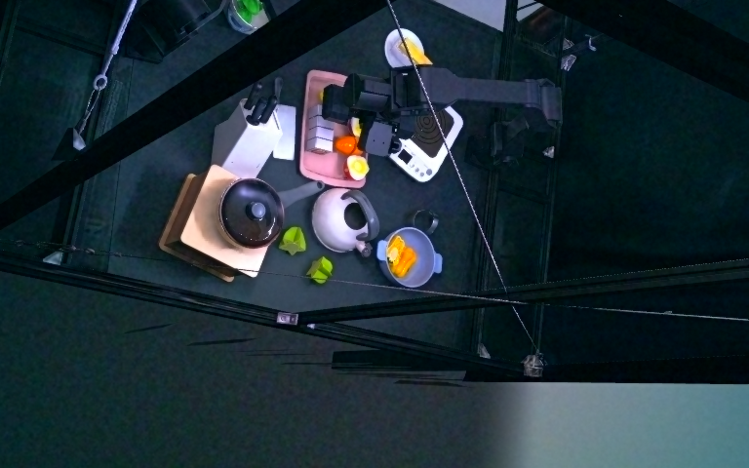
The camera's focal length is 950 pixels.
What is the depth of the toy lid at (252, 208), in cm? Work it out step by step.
Physical size ≈ 11.8 cm
Edges: (252, 178), (252, 248)
Apparent size = 248 - 178 = 70 px
Distance from the camera = focal length · physical size / apparent size = 950 · 11.8 / 70 = 160.1 cm
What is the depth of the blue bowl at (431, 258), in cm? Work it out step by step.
Physical size ≈ 12.4 cm
Edges: (391, 233), (425, 283)
Apparent size = √((425 - 391)² + (283 - 233)²) = 60 px
Distance from the camera = focal length · physical size / apparent size = 950 · 12.4 / 60 = 196.3 cm
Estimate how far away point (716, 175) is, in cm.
193.7
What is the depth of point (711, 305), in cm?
172.7
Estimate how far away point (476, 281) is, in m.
2.03
